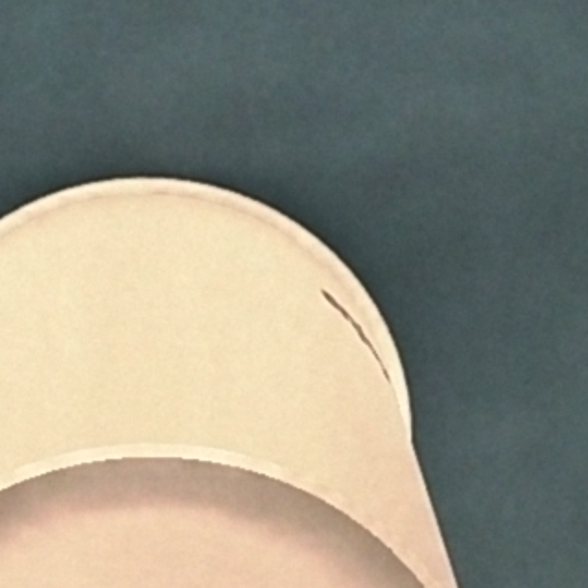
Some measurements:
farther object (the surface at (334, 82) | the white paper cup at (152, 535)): the surface at (334, 82)
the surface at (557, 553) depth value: 19.9 cm
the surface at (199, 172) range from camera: 18.2 cm
